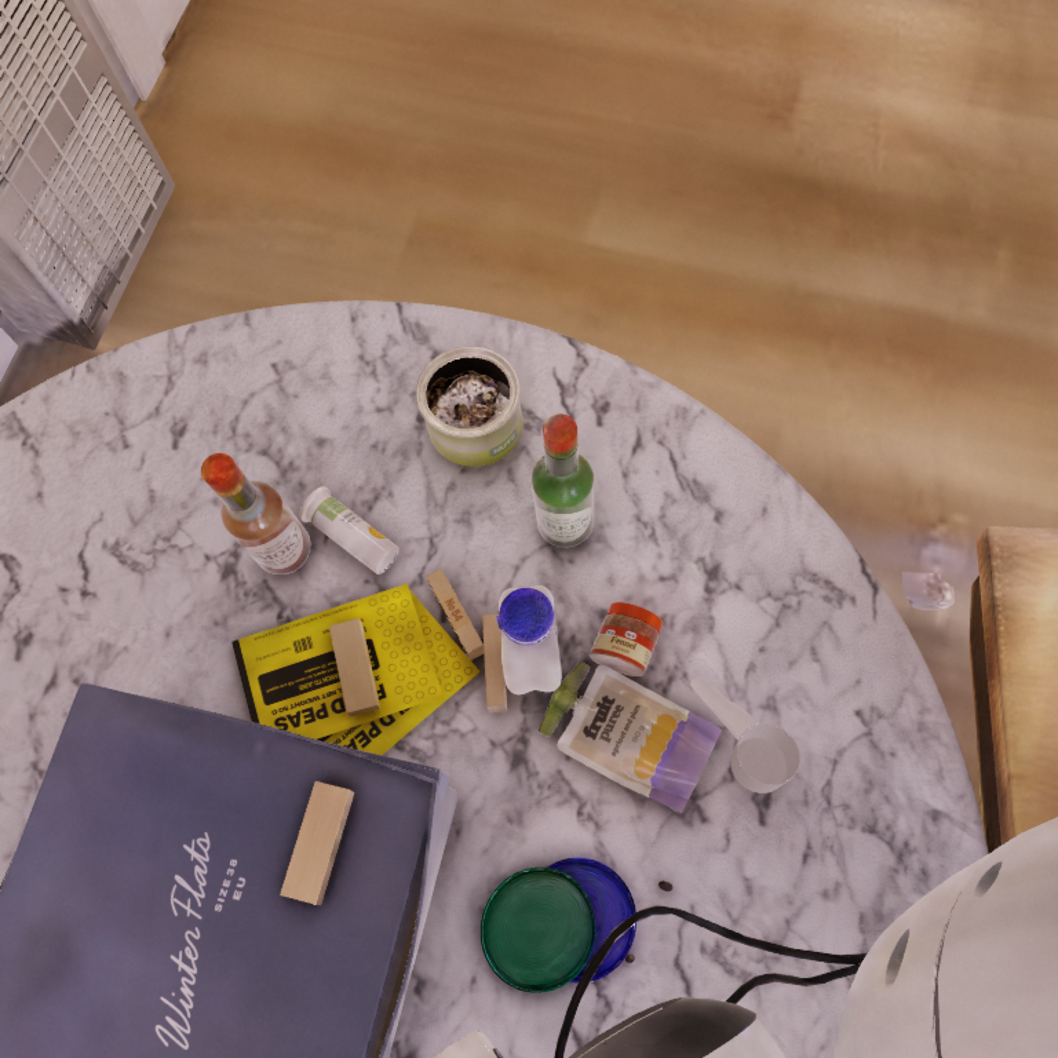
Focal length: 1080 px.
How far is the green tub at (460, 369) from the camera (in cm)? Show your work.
Actual size: about 10.4 cm
Opposite edges: (464, 347), (474, 466)
Size in pixels = sqrt((474 - 464)^2 + (466 - 347)^2) = 119 px
Distance from the camera = focal length * actual size / size in pixels = 1080 * 10.4 / 119 = 94.4 cm
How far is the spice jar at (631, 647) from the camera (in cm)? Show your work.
Actual size: about 4.5 cm
Opposite edges: (597, 633), (651, 655)
Size in pixels = sqrt((651 - 597)^2 + (655 - 633)^2) = 58 px
Distance from the camera = focal length * actual size / size in pixels = 1080 * 4.5 / 58 = 83.8 cm
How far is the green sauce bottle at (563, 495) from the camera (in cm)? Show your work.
Actual size: about 4.8 cm
Opposite edges: (533, 495), (593, 495)
Size in pixels = 593 - 533 = 60 px
Distance from the camera = focal length * actual size / size in pixels = 1080 * 4.8 / 60 = 86.4 cm
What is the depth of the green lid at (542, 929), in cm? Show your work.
Actual size: about 8.6 cm
Opposite edges: (481, 929), (596, 929)
Size in pixels = 596 - 481 = 115 px
Distance from the camera = focal length * actual size / size in pixels = 1080 * 8.6 / 115 = 80.8 cm
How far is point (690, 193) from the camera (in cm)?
194.5
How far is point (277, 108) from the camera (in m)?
2.069
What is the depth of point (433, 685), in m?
0.882
